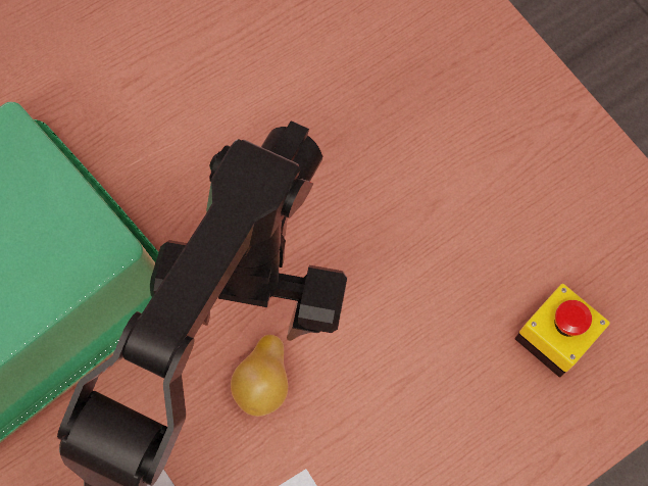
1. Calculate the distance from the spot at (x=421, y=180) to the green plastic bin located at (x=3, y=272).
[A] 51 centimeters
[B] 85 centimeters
[A] 51 centimeters
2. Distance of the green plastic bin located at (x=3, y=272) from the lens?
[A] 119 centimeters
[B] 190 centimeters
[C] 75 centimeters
[A] 119 centimeters
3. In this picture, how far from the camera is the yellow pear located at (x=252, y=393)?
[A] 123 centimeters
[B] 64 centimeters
[A] 123 centimeters
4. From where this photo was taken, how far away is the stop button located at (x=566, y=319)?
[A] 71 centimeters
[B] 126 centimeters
[B] 126 centimeters
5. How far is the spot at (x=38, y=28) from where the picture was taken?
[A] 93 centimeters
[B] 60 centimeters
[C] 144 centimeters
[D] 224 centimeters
[C] 144 centimeters
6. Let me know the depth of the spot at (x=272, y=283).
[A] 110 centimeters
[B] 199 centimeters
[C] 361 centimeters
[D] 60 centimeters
[A] 110 centimeters
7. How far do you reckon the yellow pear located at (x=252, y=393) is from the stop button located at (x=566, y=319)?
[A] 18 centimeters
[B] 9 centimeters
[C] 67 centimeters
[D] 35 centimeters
[D] 35 centimeters
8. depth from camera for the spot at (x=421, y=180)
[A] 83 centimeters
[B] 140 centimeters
[B] 140 centimeters
